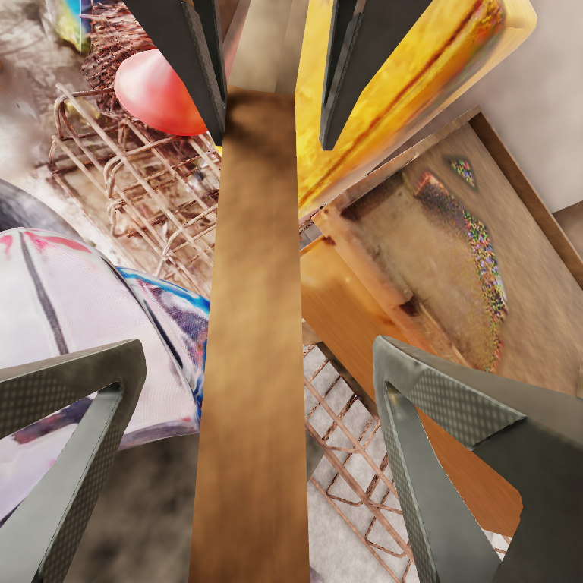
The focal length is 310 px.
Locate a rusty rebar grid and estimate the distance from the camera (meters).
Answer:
(150,241), 0.516 meters

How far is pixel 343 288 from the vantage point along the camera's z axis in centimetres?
30.5

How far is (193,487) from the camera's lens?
371 mm

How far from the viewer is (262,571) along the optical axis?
0.254 feet

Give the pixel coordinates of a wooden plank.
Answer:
(259, 477)

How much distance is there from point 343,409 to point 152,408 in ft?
1.447

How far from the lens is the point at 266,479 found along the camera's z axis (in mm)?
85

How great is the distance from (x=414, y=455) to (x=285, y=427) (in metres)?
0.035

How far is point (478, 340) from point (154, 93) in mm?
518

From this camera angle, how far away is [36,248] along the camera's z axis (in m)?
0.251

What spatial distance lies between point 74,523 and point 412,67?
0.377 m

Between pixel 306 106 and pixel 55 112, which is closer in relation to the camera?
pixel 306 106

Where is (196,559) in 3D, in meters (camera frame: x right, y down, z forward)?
(-0.024, 0.067, 0.078)

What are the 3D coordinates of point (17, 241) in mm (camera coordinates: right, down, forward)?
(-218, -40, 249)

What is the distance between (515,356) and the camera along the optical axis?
1.106 ft

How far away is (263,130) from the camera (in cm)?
12.9

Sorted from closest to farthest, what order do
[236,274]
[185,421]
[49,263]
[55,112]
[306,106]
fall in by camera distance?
[236,274]
[49,263]
[185,421]
[306,106]
[55,112]

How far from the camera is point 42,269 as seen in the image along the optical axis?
0.802 feet

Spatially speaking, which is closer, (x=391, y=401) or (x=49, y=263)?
(x=391, y=401)
